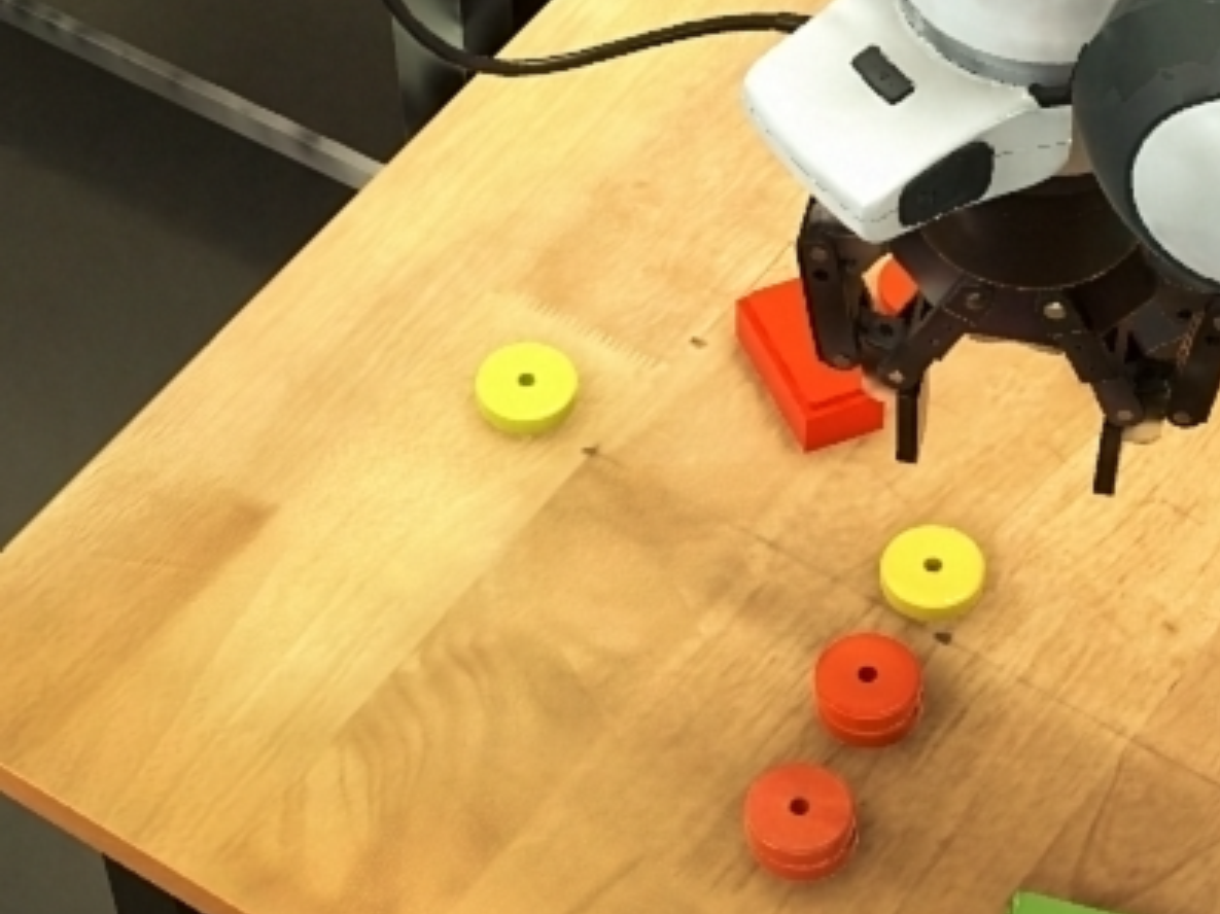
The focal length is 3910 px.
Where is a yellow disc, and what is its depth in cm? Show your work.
Pixel: (535, 393)
Endpoints: (475, 389), (577, 389)
Apparent size = 577 - 475 = 102 px
Actual size ≈ 3.7 cm
Distance = focal length * actual size / apparent size = 3910 * 3.7 / 102 = 141.8 cm
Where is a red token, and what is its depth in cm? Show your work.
Pixel: (854, 680)
Endpoints: (813, 682), (919, 682)
Apparent size = 919 - 813 = 106 px
Actual size ≈ 3.6 cm
Distance = focal length * actual size / apparent size = 3910 * 3.6 / 106 = 132.8 cm
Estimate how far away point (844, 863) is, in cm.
131.6
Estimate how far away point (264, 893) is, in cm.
130.4
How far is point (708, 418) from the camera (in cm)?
143.2
